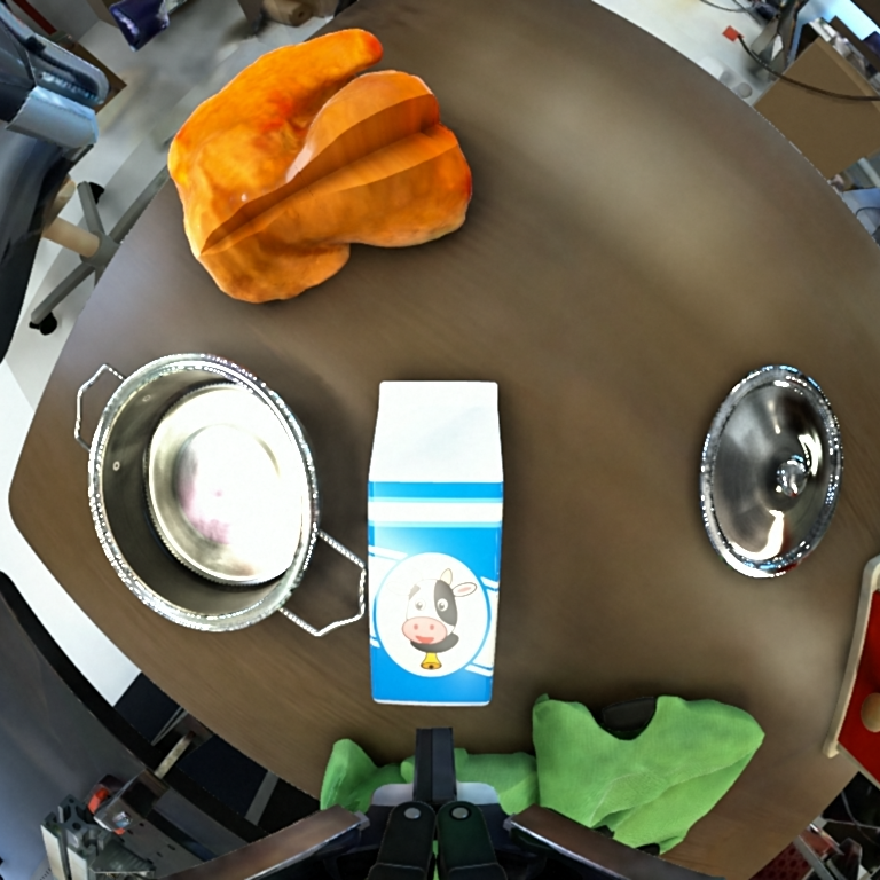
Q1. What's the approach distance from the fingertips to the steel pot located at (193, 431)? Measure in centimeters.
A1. 3.7 centimeters.

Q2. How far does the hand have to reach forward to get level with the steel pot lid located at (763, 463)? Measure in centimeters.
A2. 2.6 centimeters.

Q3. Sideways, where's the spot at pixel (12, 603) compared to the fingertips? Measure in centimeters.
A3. Left: 26.5 centimeters.

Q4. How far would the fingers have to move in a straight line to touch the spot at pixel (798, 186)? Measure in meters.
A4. 0.318 meters.

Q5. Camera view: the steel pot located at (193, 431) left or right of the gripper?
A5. Left.

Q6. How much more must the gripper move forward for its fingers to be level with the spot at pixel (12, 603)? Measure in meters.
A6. 0.044 meters.

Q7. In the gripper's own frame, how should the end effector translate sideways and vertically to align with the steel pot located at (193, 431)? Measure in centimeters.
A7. Left: 10.0 centimeters, up: 11.1 centimeters.

